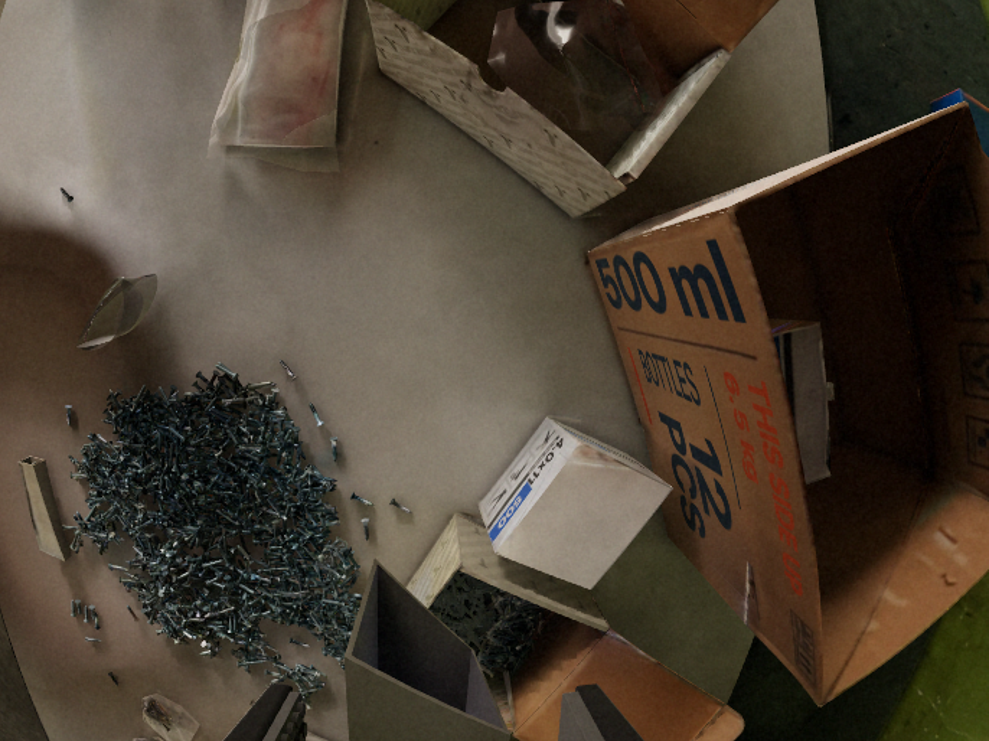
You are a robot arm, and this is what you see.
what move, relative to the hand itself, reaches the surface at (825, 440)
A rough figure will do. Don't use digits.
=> right: twenty-nine centimetres / up: four centimetres / forward: twenty-three centimetres
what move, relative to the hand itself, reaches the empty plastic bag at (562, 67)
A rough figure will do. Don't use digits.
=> right: nine centimetres / up: thirty centimetres / forward: twenty centimetres
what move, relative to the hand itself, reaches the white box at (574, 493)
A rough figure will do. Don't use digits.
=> right: nine centimetres / up: two centimetres / forward: twenty-five centimetres
